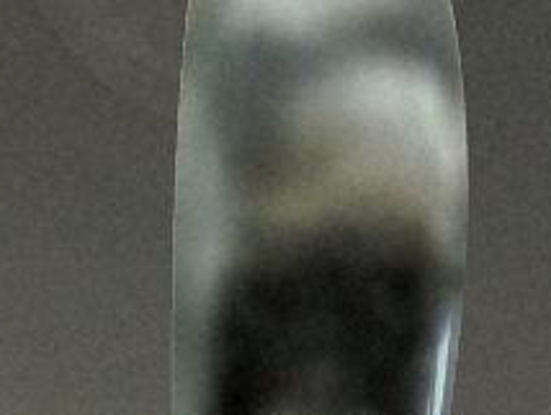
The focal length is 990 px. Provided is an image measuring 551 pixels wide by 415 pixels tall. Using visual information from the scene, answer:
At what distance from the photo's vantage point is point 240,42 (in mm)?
49

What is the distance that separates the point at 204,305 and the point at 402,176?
0.011 m

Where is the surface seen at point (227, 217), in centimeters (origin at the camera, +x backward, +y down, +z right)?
(-4.8, 0.1, -0.2)

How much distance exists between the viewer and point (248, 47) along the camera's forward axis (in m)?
0.049

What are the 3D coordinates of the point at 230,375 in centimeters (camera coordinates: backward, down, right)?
(-4.9, 0.8, -0.2)

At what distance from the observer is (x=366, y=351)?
0.049 metres

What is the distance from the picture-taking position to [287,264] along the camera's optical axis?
0.156 ft

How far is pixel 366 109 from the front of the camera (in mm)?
48

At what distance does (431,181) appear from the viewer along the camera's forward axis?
0.048 meters

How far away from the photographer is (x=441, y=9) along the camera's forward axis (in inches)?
2.06

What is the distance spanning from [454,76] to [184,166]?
0.047 ft

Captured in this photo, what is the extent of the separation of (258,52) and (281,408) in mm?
18

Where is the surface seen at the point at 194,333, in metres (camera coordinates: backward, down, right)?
(-0.049, 0.006, -0.004)

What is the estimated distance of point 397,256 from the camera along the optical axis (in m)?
0.048

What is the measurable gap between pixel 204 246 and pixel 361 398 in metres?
0.011

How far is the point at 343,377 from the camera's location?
0.049 m
